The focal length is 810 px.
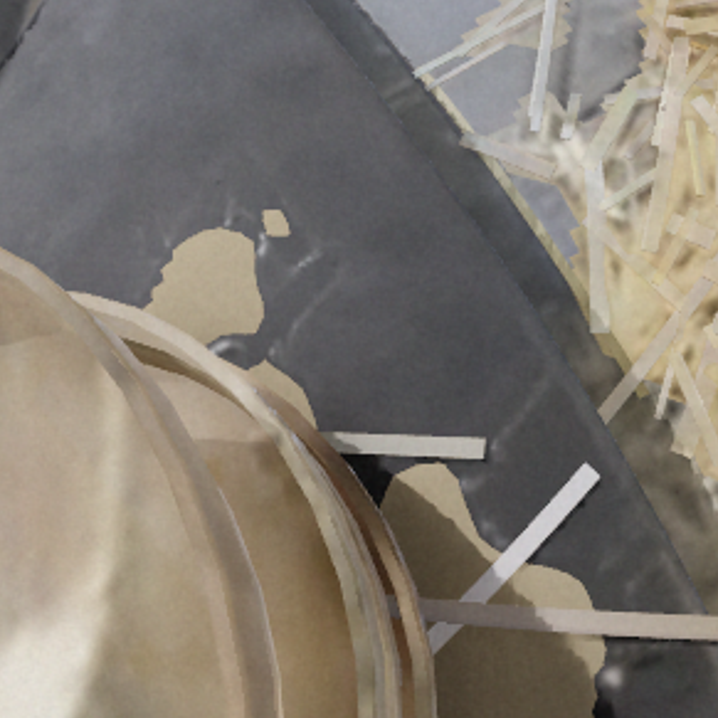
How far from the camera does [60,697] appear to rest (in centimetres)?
11.4

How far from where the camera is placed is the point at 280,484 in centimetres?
15.0

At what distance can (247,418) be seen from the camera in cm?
15.1

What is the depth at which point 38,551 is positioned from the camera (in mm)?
122

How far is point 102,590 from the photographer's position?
0.383 feet

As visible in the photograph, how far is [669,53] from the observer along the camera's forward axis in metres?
0.25

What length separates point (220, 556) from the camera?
8.3 cm

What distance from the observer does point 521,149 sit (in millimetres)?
259

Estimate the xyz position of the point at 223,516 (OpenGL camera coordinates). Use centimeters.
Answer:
(-1.6, -1.8, -9.1)

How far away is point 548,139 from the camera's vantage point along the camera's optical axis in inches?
10.10
